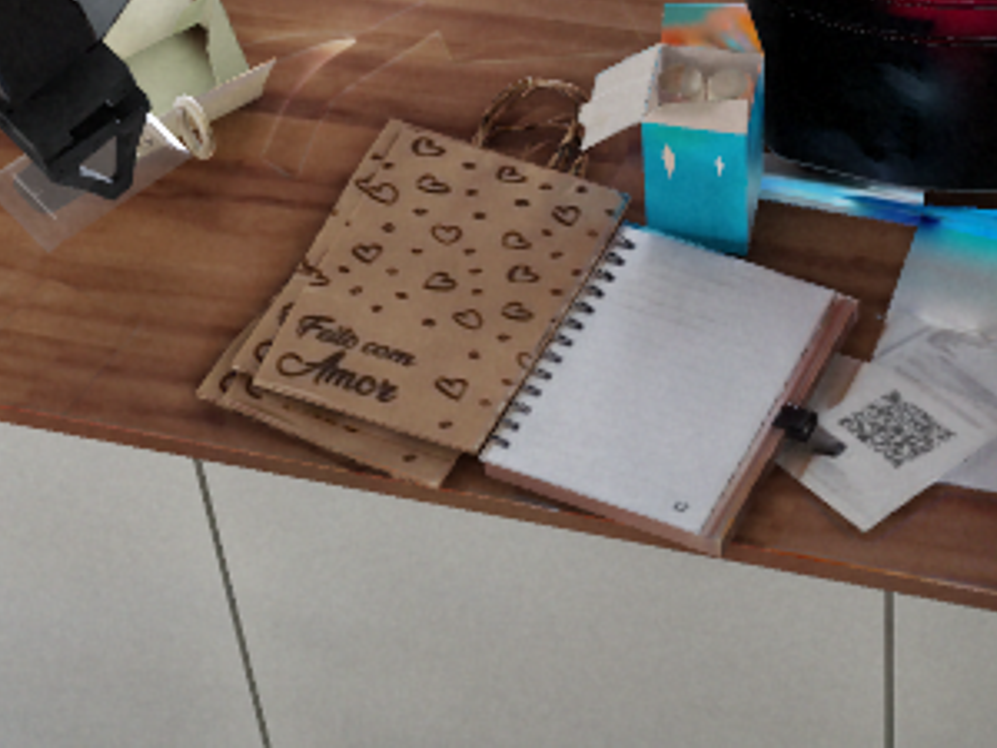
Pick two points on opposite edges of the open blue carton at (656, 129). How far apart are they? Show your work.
Actual size ≈ 9.6 cm
Endpoints: (584, 129), (763, 129)
Size in the image = 763 - 584 = 179 px
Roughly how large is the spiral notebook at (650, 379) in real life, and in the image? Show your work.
Actual size ≈ 14.9 cm
Endpoints: (549, 343), (810, 436)
Size in the image = √((810 - 549)² + (436 - 343)²) = 277 px
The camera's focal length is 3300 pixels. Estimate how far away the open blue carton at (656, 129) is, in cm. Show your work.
Distance from the camera = focal length × actual size / size in the image = 3300 × 9.6 / 179 = 177.0 cm
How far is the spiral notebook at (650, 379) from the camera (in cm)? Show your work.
Distance from the camera = focal length × actual size / size in the image = 3300 × 14.9 / 277 = 177.5 cm
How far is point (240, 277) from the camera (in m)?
1.892
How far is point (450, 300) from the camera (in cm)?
182.6
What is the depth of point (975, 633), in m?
1.692
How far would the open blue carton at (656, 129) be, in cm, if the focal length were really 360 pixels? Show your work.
Distance from the camera = focal length × actual size / size in the image = 360 × 9.6 / 179 = 19.3 cm
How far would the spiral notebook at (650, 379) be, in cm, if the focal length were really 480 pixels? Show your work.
Distance from the camera = focal length × actual size / size in the image = 480 × 14.9 / 277 = 25.8 cm
